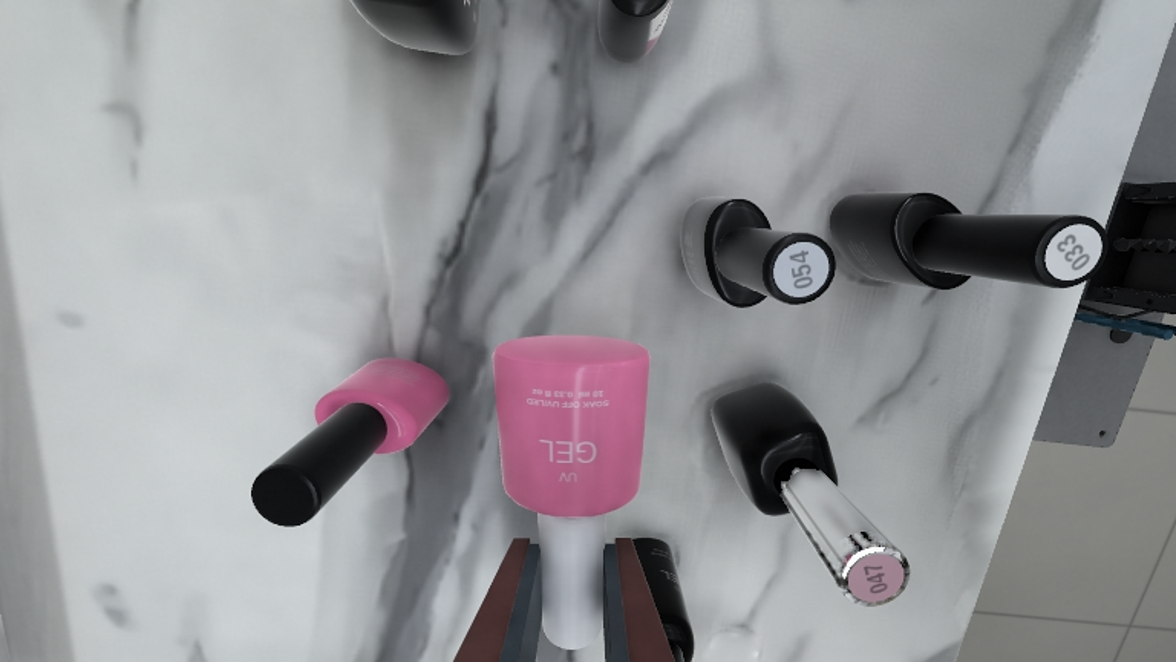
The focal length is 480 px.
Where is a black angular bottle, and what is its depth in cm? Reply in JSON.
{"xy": [751, 416], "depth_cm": 16.2}
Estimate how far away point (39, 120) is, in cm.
16.4
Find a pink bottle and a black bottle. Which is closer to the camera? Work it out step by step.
Pink bottle: at (567, 472), depth ~ 10.3 cm
Black bottle: at (875, 249), depth ~ 14.9 cm
Depths: 10.3 < 14.9
Closer: pink bottle
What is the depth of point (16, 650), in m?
0.215
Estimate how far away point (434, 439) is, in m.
0.191
